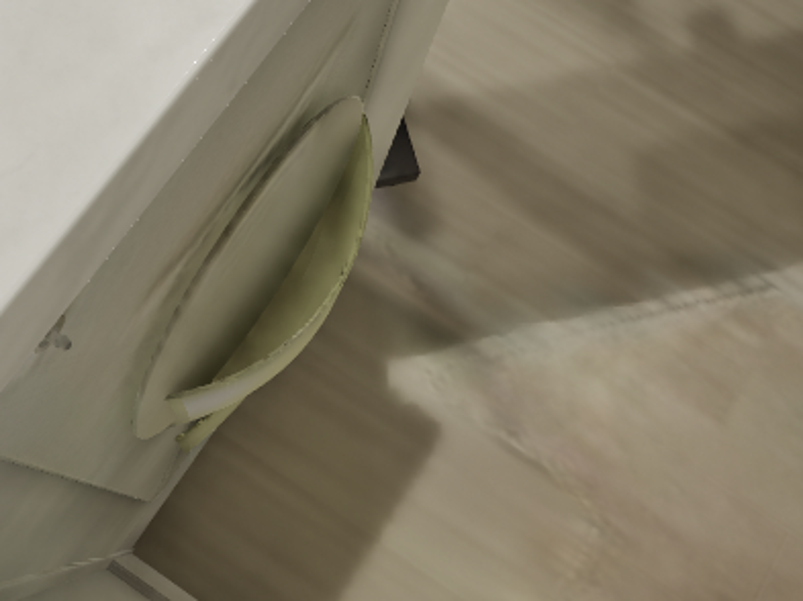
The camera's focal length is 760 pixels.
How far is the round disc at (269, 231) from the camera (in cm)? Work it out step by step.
Physical span ≈ 26.9 cm
Edges: (135, 433), (358, 98)
Apparent span = √((358 − 135)² + (433 − 98)²) = 402 px
Depth = focal length × physical span / apparent span = 760 × 26.9 / 402 = 50.9 cm
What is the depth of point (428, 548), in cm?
112.1
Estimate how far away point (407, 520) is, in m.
1.128
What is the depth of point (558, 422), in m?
1.177
